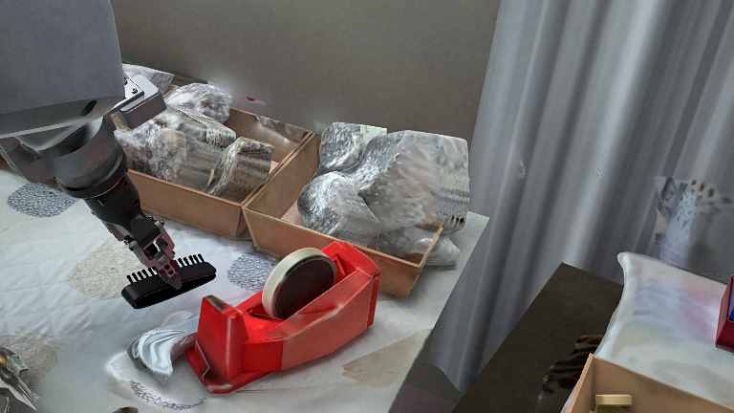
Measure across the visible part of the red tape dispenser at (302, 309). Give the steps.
True size ≈ 23.1 cm
Endpoints: (185, 359), (380, 277)
Apparent size = √((380 - 185)² + (359 - 277)²) = 212 px
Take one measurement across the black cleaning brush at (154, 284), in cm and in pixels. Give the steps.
True size ≈ 11.1 cm
Endpoints: (122, 295), (212, 265)
Apparent size = √((212 - 122)² + (295 - 265)²) = 95 px
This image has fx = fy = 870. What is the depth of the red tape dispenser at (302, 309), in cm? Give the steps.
Distance = focal length · true size / apparent size = 870 · 23.1 / 212 = 94.8 cm
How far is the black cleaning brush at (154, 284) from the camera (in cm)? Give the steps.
Distance = focal length · true size / apparent size = 870 · 11.1 / 95 = 101.7 cm
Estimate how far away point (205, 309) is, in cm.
89.8
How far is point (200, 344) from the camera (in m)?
0.932
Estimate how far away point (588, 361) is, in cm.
90.9
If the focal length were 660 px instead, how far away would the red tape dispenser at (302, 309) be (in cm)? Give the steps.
Distance = focal length · true size / apparent size = 660 · 23.1 / 212 = 71.9 cm
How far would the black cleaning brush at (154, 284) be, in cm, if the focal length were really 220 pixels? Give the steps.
Distance = focal length · true size / apparent size = 220 · 11.1 / 95 = 25.7 cm
